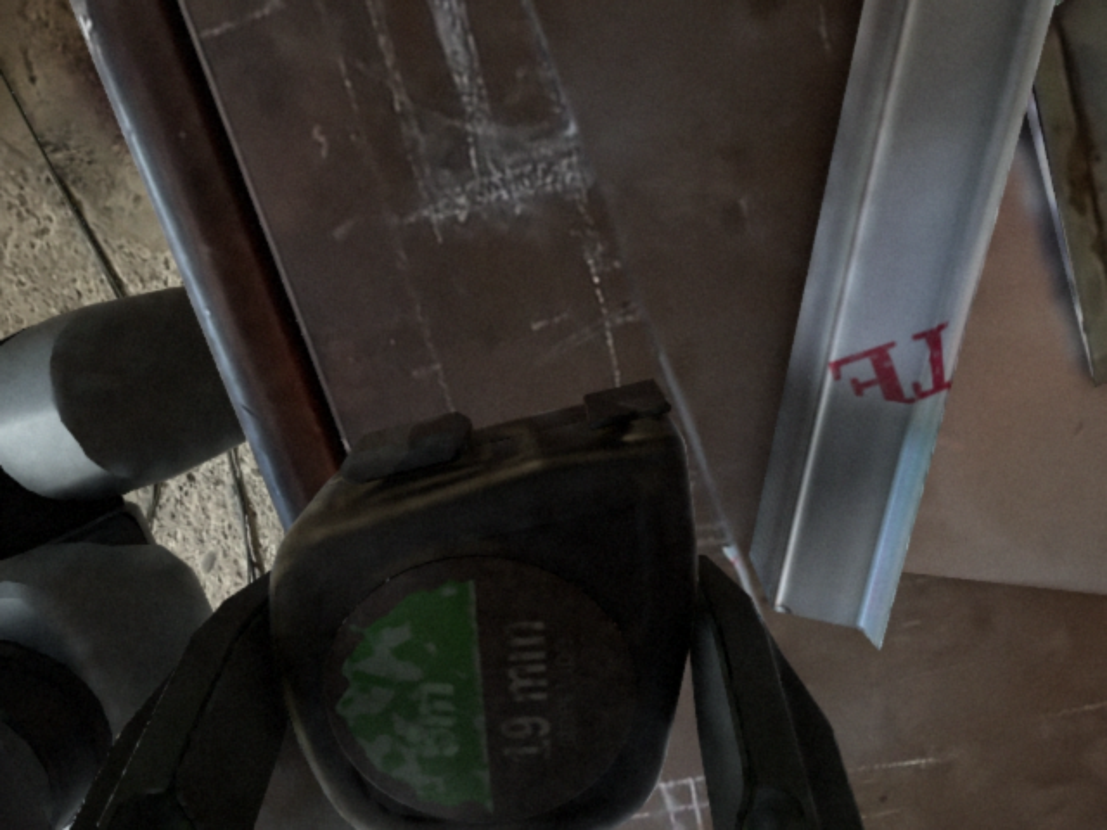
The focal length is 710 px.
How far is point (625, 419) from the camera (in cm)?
11.7
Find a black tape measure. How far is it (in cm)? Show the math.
Position in the image: (436, 597)
Edges: (269, 604), (697, 604)
Apparent size = 697 − 269 = 428 px
True size ≈ 6.9 cm
Depth = focal length × true size / apparent size = 710 × 6.9 / 428 = 11.4 cm
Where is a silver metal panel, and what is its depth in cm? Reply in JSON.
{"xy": [934, 178], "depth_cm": 18.3}
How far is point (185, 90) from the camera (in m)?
0.23
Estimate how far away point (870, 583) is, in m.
0.21
